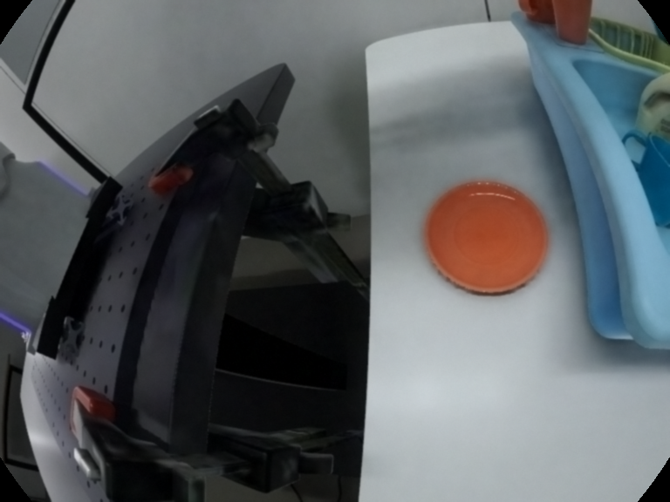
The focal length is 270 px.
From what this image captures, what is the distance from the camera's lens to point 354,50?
0.529 meters

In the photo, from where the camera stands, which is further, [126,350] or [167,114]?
[167,114]

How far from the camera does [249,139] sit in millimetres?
151

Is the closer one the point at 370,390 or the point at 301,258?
the point at 370,390

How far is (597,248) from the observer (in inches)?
4.51

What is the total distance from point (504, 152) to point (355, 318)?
56.0 centimetres

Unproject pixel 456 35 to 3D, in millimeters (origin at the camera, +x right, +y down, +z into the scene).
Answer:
(250, -444, 393)

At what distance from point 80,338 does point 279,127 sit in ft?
2.481

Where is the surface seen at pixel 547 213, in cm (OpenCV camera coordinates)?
(17.5, -3.1, 17.4)

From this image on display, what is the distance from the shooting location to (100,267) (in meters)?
0.180

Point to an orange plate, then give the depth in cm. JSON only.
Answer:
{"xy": [463, 232], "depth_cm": 19.5}

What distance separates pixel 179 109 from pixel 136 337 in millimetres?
833

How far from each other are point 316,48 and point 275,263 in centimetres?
87.3

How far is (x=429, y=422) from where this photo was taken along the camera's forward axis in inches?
5.63

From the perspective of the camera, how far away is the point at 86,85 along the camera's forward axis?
0.517 meters

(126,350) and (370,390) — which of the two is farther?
(370,390)

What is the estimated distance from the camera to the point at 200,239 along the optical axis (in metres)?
0.142

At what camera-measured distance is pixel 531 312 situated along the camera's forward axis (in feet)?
0.487
